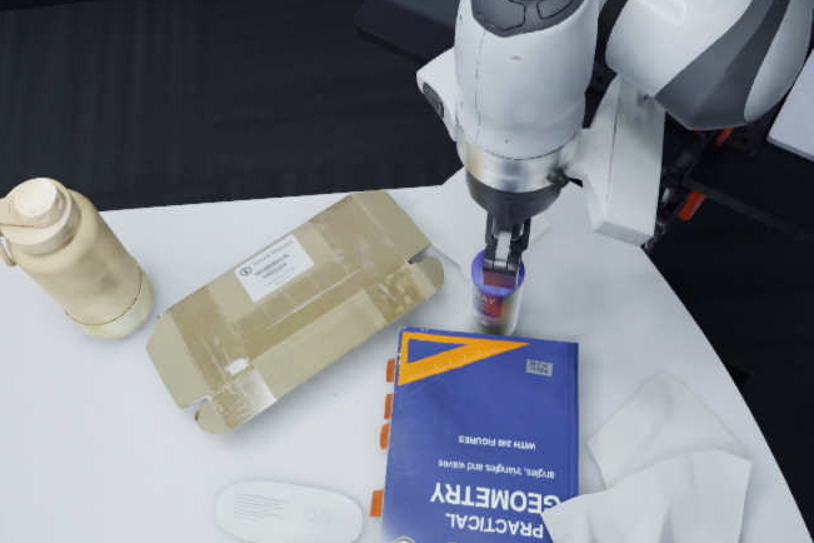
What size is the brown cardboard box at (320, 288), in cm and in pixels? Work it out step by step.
Actual span ≈ 31.6 cm
Opposite edges: (167, 391), (417, 225)
Apparent span = √((417 - 167)² + (391 - 225)²) = 300 px
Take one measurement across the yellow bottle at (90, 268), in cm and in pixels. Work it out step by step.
Actual span ≈ 8.6 cm
Opposite edges: (53, 299), (121, 244)
Apparent span = √((121 - 53)² + (299 - 244)²) = 87 px
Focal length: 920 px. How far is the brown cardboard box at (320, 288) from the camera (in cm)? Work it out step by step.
Distance = focal length × actual span / apparent span = 920 × 31.6 / 300 = 96.9 cm
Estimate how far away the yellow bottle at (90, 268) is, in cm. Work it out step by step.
Distance = focal length × actual span / apparent span = 920 × 8.6 / 87 = 90.9 cm
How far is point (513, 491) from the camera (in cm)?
87.3
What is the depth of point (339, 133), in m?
1.986
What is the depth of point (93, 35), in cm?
219.4
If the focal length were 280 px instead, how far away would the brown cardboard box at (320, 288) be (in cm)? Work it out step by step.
Distance = focal length × actual span / apparent span = 280 × 31.6 / 300 = 29.5 cm
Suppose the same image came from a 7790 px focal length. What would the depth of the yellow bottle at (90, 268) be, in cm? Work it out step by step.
Distance = focal length × actual span / apparent span = 7790 × 8.6 / 87 = 770.0 cm
